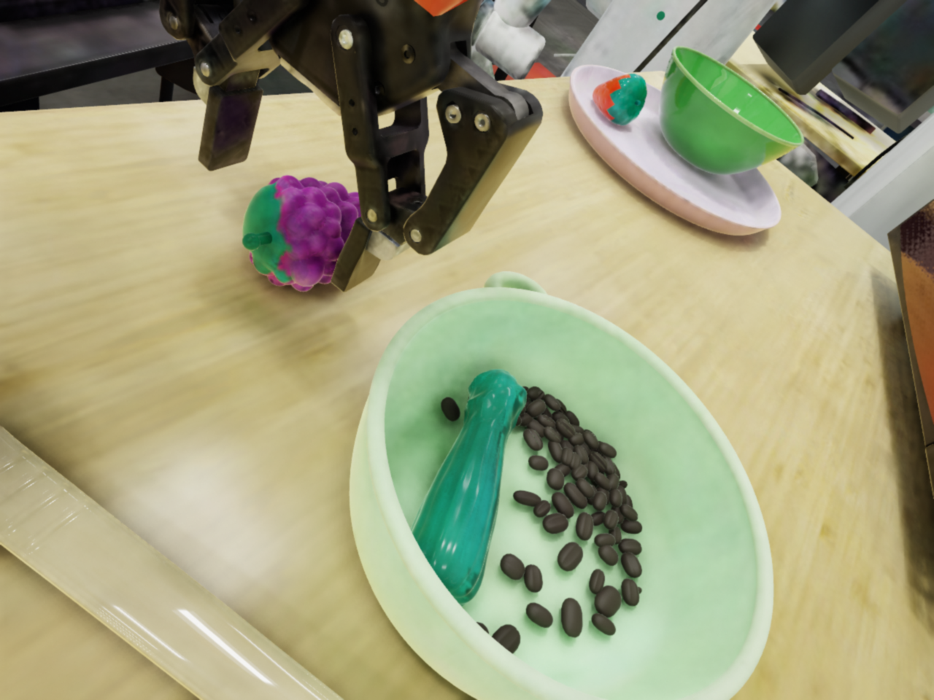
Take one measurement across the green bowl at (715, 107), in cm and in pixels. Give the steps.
Real size ~ 13.1 cm
Edge pixels: (662, 81), (772, 160)
Apparent size = sqrt((772 - 662)**2 + (160 - 81)**2) = 135 px
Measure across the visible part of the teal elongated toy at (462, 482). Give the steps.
Real size ~ 2.4 cm
Edge pixels: (435, 476), (499, 492)
Apparent size = sqrt((499 - 435)**2 + (492 - 476)**2) = 66 px
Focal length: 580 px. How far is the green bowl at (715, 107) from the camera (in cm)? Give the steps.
Distance from the camera = focal length * real size / apparent size = 580 * 13.1 / 135 = 56.3 cm
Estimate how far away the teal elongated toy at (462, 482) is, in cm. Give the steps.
Distance from the camera = focal length * real size / apparent size = 580 * 2.4 / 66 = 21.1 cm
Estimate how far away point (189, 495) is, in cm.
18.8
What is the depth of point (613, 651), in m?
0.215
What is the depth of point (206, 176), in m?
0.283
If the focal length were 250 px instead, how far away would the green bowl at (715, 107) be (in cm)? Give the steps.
Distance from the camera = focal length * real size / apparent size = 250 * 13.1 / 135 = 24.3 cm
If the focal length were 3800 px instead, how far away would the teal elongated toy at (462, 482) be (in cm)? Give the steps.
Distance from the camera = focal length * real size / apparent size = 3800 * 2.4 / 66 = 138.2 cm
